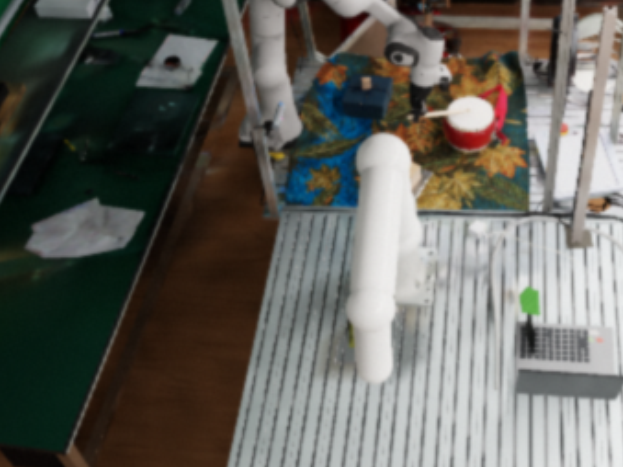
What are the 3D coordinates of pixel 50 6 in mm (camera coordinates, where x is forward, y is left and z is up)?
(3456, 928, 809)

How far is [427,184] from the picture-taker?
3154 mm

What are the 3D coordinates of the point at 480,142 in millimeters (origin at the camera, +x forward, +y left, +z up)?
(3171, -565, 304)

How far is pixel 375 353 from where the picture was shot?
202.6 cm

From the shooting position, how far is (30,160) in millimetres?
3465

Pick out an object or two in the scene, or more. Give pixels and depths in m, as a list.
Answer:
- wiping paper [113, 225]: 3.225 m
- laptop [546, 361]: 2.579 m
- red drum [476, 135]: 3.149 m

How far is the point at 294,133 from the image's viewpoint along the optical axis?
10.871ft

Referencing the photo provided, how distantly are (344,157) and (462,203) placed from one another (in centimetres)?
45.3

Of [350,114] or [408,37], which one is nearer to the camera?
[408,37]

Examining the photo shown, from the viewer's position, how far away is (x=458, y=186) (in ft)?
10.276

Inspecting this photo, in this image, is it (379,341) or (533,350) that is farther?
(533,350)

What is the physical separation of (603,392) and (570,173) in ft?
2.838

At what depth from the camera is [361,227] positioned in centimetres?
204.7

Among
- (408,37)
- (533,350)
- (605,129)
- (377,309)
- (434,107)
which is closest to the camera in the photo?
(377,309)

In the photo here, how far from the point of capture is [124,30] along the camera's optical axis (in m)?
3.882

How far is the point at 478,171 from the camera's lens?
3.162 m

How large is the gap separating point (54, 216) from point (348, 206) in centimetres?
100.8

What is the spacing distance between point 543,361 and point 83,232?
1.567m
